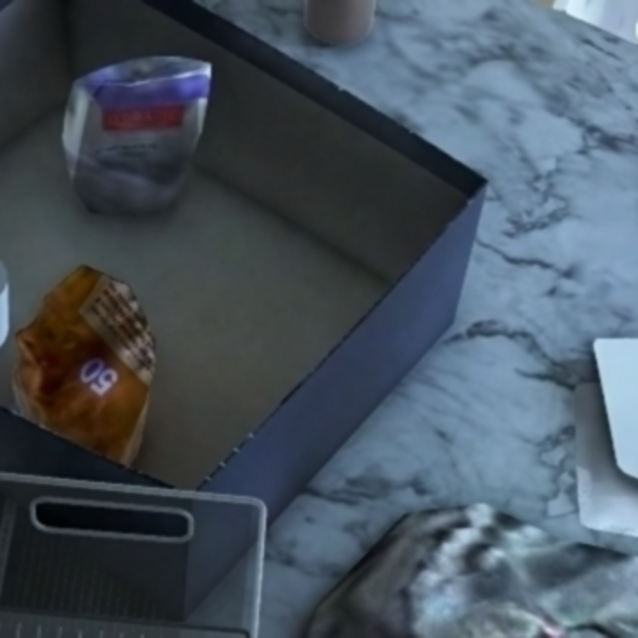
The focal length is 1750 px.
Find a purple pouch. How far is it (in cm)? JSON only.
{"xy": [114, 149], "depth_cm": 102.2}
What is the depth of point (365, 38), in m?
1.214
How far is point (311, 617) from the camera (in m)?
0.918
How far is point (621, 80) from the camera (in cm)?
121.5
